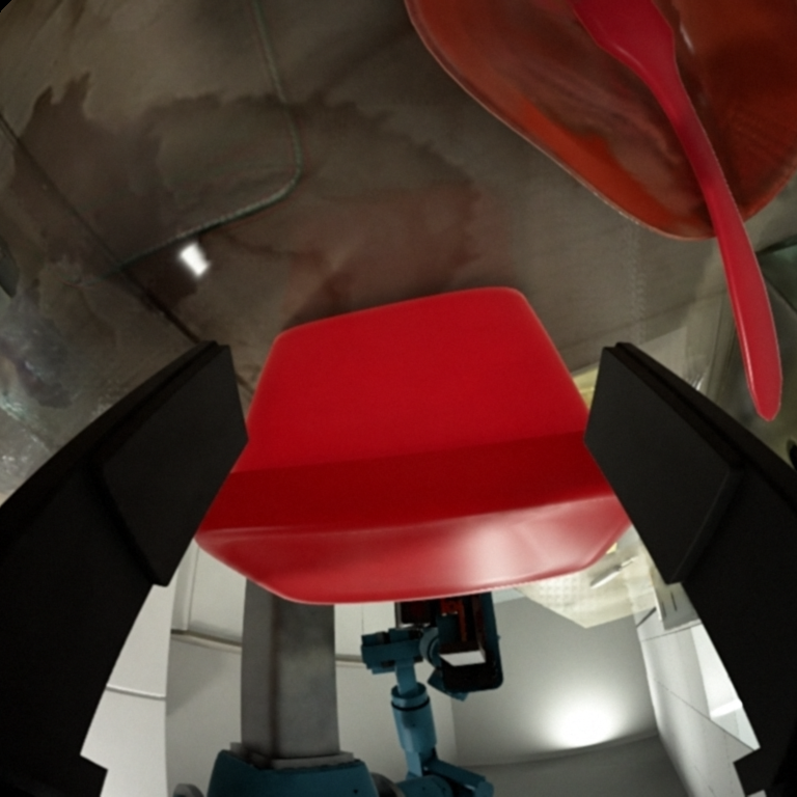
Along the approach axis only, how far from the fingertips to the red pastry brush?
Depth-wise, along the approach, the red pastry brush lies in front of the fingers by 5.3 cm.
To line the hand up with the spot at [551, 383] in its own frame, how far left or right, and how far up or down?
In the gripper frame, pointing the fingers straight at the spot at [551, 383] calls for a shift of 5.0 cm right and 2.7 cm down.
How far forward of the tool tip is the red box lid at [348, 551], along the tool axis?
Looking down the gripper's axis, the fingertips are behind the red box lid at [348, 551] by 2.5 cm.
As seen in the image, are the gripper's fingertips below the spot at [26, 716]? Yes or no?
No.
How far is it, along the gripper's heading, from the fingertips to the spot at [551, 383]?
In the pointing direction, the distance still to close between the jaws and the spot at [551, 383] is 6.2 cm.
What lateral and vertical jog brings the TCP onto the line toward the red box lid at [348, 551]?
In the wrist camera view, aligning the jaws with the red box lid at [348, 551] takes a move of 2.6 cm left and 7.3 cm down.
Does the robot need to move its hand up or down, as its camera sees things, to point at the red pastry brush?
To aim directly at the red pastry brush, the end effector must shift, in its own camera frame, up.
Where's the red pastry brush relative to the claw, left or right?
In this image, the red pastry brush sits on the gripper's right.
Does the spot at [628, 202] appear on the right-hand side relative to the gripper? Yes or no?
Yes
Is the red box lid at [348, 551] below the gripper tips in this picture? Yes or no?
Yes.
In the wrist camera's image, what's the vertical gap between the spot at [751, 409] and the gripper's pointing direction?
To line the gripper up with the spot at [751, 409] in its own frame, it must move 8.1 cm down.
